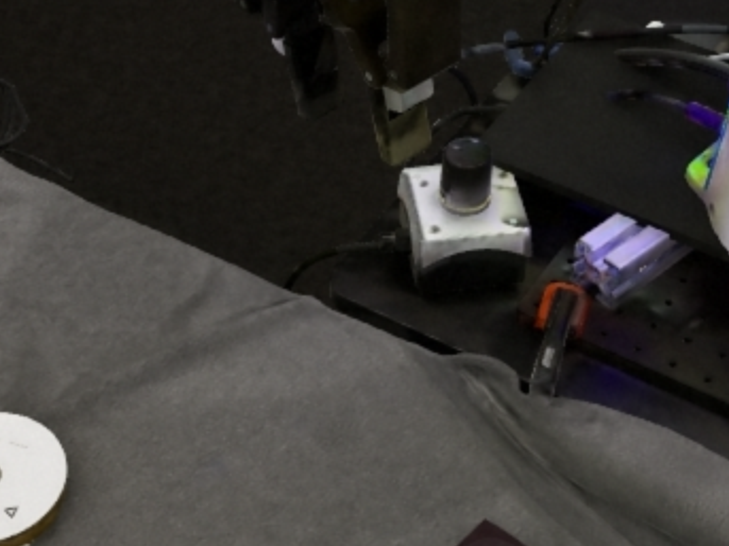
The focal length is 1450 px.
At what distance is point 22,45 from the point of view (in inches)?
95.62

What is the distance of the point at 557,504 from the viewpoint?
2.993 ft

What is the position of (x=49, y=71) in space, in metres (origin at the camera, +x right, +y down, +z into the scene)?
(-0.513, -0.329, 2.381)

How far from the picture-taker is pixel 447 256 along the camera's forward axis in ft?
3.32

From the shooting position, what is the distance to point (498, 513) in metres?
0.91

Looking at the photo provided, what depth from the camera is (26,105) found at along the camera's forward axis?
2320 mm

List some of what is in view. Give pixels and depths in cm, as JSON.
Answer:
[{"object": "ribbon spool", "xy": [20, 474], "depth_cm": 90.1}]

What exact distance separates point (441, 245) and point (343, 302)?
8.8 cm

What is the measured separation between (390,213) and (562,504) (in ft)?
0.94

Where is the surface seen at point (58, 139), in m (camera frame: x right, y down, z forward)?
(-0.475, -0.208, 2.263)

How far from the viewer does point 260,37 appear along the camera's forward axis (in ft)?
8.03

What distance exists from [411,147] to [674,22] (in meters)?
0.75

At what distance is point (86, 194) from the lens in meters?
2.17

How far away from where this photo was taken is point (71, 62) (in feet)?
7.87

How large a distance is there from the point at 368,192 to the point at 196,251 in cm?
112.5
